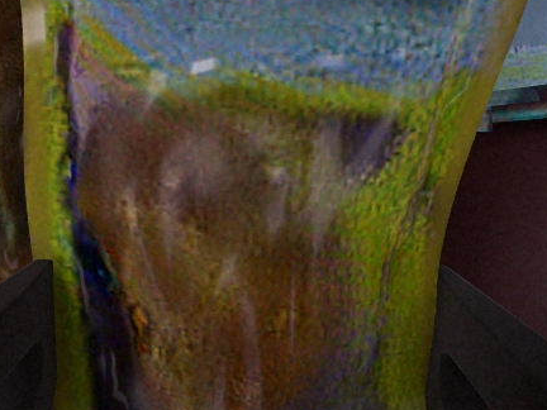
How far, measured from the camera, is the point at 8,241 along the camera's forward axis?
18.6cm

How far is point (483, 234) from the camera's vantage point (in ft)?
0.724

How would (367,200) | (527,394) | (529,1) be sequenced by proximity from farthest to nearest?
(529,1), (367,200), (527,394)

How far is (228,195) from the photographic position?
0.316ft

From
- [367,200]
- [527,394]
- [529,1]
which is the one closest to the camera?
[527,394]

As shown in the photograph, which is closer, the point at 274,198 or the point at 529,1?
the point at 274,198

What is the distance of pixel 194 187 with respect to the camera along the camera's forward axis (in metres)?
0.097

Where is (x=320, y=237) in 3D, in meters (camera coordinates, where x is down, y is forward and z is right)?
(0.005, 0.098, 0.007)

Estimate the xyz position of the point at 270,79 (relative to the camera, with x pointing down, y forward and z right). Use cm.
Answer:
(-1.7, 9.3, 0.0)

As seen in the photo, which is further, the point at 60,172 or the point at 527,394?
the point at 60,172

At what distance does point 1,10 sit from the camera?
0.178 metres

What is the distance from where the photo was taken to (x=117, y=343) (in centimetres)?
11.2

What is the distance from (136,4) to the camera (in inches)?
3.97

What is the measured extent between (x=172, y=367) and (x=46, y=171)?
0.037m

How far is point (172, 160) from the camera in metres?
0.096

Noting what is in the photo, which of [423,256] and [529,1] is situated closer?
[423,256]

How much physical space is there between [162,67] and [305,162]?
0.024 metres

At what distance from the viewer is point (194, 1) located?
9.9 cm

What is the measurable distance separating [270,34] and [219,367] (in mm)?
50

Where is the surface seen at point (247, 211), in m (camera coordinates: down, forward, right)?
(0.001, 0.097, -0.004)

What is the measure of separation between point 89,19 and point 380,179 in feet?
0.162

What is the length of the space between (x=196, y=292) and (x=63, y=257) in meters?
0.025

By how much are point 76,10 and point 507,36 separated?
6.5 centimetres
